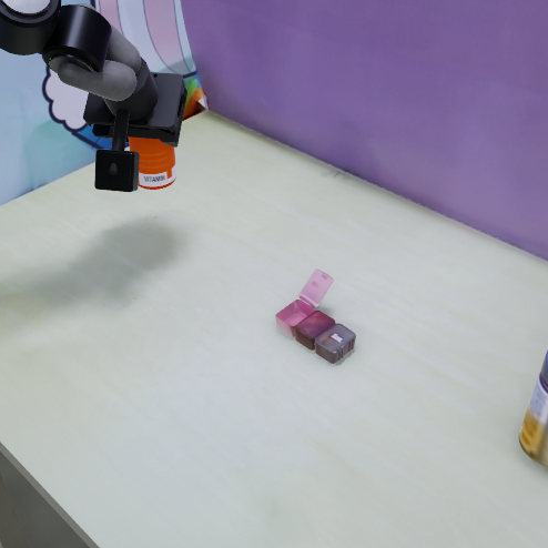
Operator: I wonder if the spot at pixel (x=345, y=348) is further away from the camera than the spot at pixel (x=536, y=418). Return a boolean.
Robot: True
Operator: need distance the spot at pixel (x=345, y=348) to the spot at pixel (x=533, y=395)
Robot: 19.4 centimetres
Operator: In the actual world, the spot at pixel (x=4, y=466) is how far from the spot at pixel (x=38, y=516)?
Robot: 15.6 centimetres
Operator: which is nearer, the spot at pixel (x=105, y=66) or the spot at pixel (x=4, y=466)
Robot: The spot at pixel (x=105, y=66)
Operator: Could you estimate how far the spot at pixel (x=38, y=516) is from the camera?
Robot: 144.8 centimetres
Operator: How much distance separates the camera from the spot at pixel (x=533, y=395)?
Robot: 65.0 centimetres
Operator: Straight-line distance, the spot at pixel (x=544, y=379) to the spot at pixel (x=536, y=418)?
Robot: 4.2 centimetres
